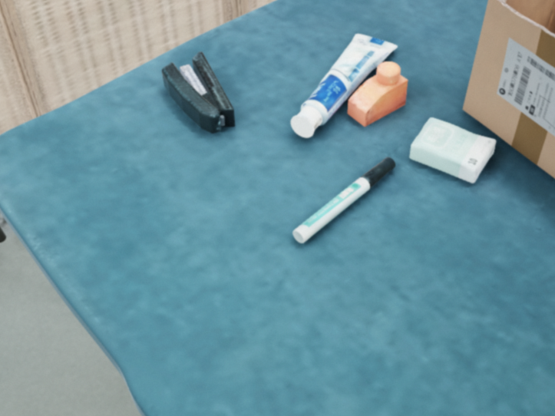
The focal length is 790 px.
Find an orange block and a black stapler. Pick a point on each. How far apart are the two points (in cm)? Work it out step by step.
Orange block: pixel (368, 108), depth: about 88.4 cm
Black stapler: pixel (180, 86), depth: about 92.7 cm
Difference across the image: about 21.5 cm
Depth difference = 92.7 - 88.4 = 4.3 cm
Straight-line distance = sqrt(difference across the image^2 + depth difference^2) = sqrt(21.5^2 + 4.3^2) = 21.9 cm
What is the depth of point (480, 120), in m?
0.89
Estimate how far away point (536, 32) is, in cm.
75.5
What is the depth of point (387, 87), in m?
0.89
